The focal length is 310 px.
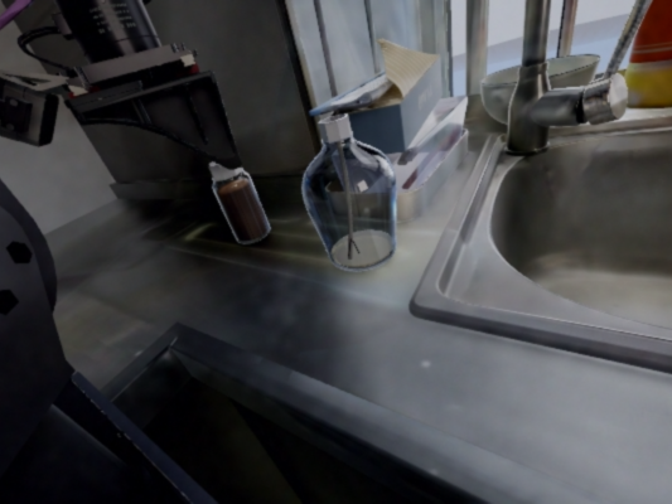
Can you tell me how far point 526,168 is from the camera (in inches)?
14.77

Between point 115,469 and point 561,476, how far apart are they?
0.160 m

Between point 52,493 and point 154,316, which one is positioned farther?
point 154,316

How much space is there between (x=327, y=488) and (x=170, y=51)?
0.463m

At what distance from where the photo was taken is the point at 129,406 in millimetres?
202

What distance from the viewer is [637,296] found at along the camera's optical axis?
0.390m

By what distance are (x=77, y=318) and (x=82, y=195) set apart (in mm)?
485

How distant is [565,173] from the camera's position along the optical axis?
389 millimetres

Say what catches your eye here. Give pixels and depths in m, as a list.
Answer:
- chrome faucet spout (535, 43): 0.319 m
- clear bottle (336, 178): 0.202 m
- metallic faucet (530, 119): 0.349 m
- open cardboard box (388, 125): 0.255 m
- faucet lever (600, 103): 0.298 m

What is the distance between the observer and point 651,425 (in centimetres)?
12.7

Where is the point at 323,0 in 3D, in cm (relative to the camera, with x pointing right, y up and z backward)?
(-1.6, 27.9, -34.1)

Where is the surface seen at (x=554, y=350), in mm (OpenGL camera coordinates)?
(108, -49, -160)

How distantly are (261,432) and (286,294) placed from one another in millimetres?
242

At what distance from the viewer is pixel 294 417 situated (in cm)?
16.8

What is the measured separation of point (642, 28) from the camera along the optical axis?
35.1 centimetres

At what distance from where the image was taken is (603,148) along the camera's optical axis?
0.368m

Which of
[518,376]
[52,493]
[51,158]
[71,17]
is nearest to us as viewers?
[52,493]

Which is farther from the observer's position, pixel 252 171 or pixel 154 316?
pixel 252 171
